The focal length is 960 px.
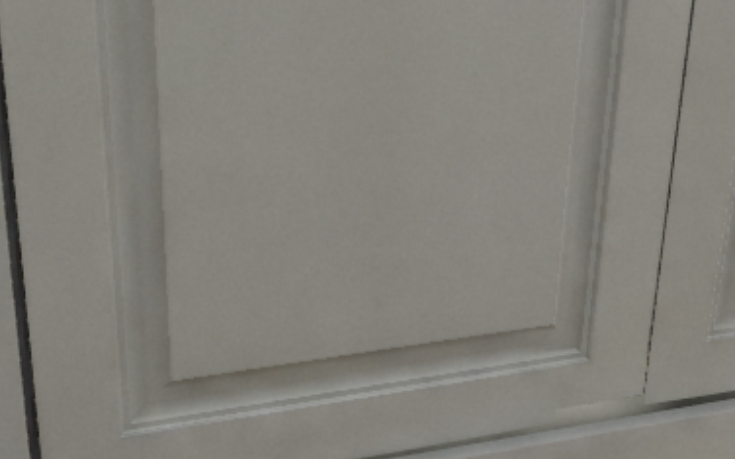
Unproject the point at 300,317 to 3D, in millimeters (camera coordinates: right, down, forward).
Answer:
(-39, 51, 549)

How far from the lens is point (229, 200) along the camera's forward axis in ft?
1.674

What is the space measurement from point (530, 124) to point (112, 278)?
255mm

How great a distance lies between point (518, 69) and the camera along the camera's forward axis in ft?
1.818

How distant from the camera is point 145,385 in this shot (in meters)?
0.531

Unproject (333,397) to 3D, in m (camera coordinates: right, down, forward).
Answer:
(-0.021, 0.101, 0.577)

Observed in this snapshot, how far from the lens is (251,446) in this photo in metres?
0.563

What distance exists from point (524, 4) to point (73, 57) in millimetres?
250

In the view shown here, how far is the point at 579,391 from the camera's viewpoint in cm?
64.6

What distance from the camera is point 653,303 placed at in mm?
647

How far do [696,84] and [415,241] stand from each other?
20.0 cm

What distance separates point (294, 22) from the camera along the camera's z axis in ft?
1.621

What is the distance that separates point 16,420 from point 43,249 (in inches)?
3.86

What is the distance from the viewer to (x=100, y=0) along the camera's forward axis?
17.94 inches

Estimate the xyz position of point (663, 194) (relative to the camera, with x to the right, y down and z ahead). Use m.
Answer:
(0.184, -0.022, 0.622)

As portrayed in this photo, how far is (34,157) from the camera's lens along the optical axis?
46.3 cm
